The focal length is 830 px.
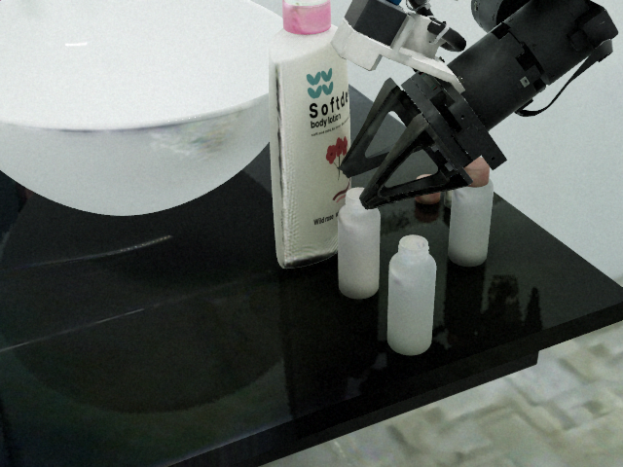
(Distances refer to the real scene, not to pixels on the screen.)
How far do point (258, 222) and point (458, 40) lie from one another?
267 millimetres

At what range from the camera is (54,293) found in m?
0.674

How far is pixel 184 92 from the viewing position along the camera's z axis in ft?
2.967

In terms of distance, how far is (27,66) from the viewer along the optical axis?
874mm

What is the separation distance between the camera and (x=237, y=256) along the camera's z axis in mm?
712

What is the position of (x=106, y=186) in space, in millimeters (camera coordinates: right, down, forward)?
(-164, -38, 661)

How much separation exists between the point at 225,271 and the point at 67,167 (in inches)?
6.00

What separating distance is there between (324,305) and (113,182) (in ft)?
0.635

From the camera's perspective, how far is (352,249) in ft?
2.063

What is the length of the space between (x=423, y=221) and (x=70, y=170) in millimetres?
311

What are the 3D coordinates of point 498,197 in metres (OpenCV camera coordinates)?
(0.178, -0.035, 0.785)

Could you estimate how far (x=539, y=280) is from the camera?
0.670 m

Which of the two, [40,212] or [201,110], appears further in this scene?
[201,110]

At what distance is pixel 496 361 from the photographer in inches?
24.10

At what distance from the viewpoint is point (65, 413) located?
55.8cm

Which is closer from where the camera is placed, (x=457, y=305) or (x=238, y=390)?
(x=238, y=390)

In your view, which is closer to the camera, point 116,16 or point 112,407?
point 112,407
